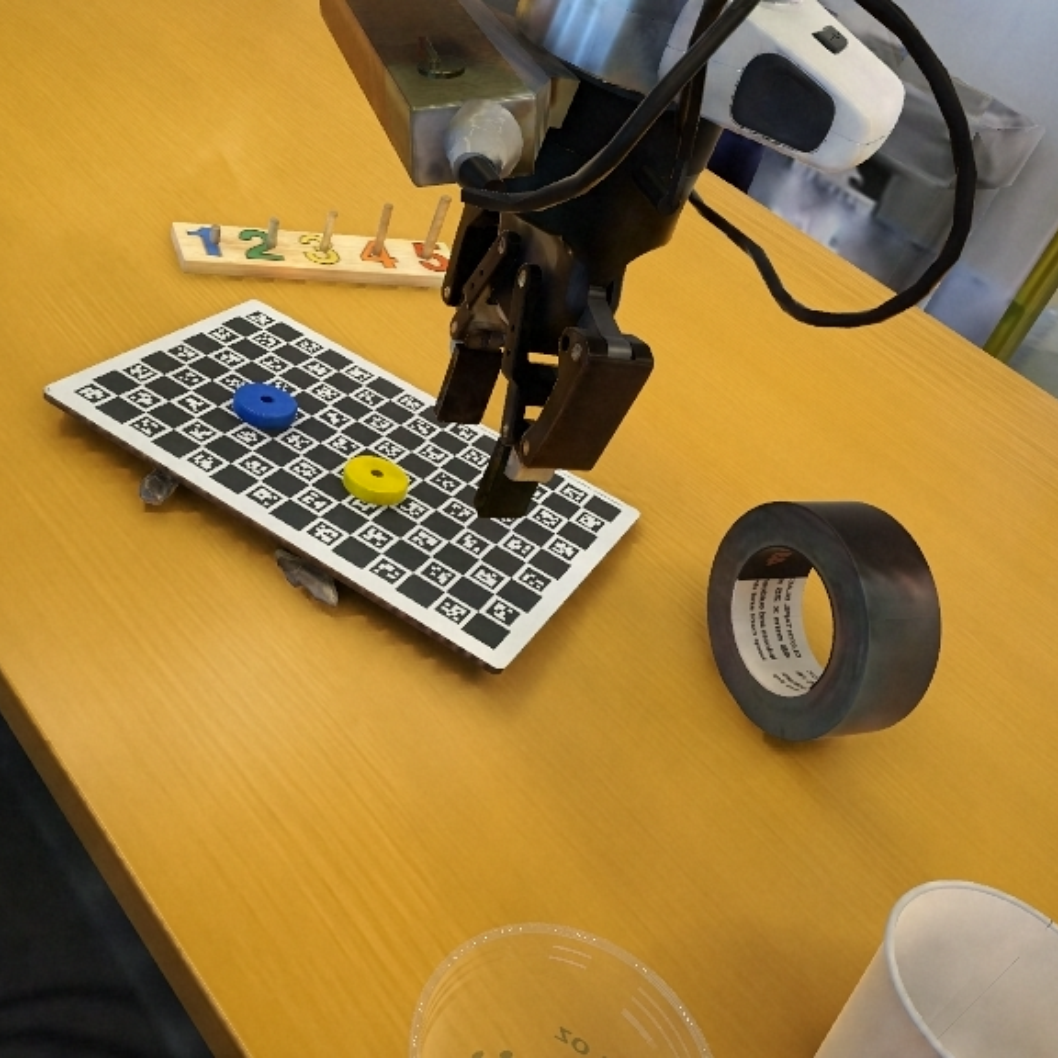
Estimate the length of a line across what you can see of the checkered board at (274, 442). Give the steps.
True size ≈ 30.0 cm
Edge pixels: (118, 356), (563, 602)
Apparent size = sqrt((563 - 118)^2 + (602 - 356)^2) = 508 px
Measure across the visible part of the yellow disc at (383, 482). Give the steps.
True size ≈ 3.7 cm
Edge pixels: (343, 472), (407, 489)
Apparent size = sqrt((407 - 343)^2 + (489 - 472)^2) = 66 px
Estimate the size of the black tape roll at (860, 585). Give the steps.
True size ≈ 11.6 cm
Edge pixels: (824, 501), (824, 737)
Apparent size = 737 - 501 = 236 px
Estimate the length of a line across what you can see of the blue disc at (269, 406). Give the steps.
True size ≈ 3.7 cm
Edge pixels: (233, 406), (297, 406)
Apparent size = 297 - 233 = 64 px
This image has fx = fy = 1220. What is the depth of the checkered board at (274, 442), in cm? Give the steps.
Depth = focal length * true size / apparent size = 1220 * 30.0 / 508 = 72.0 cm
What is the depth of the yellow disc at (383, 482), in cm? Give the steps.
Depth = focal length * true size / apparent size = 1220 * 3.7 / 66 = 68.4 cm
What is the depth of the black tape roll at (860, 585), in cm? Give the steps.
Depth = focal length * true size / apparent size = 1220 * 11.6 / 236 = 60.0 cm
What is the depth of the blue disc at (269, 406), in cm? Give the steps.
Depth = focal length * true size / apparent size = 1220 * 3.7 / 64 = 70.5 cm
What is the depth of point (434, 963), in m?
0.50
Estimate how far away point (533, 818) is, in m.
0.57
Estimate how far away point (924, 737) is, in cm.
68.0
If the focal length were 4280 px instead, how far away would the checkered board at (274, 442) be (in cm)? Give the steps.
Depth = focal length * true size / apparent size = 4280 * 30.0 / 508 = 252.8 cm
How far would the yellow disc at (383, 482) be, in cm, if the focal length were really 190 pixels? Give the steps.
Depth = focal length * true size / apparent size = 190 * 3.7 / 66 = 10.7 cm
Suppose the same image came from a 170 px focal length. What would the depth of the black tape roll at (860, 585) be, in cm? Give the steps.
Depth = focal length * true size / apparent size = 170 * 11.6 / 236 = 8.4 cm
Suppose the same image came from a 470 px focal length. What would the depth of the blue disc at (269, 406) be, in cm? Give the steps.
Depth = focal length * true size / apparent size = 470 * 3.7 / 64 = 27.2 cm
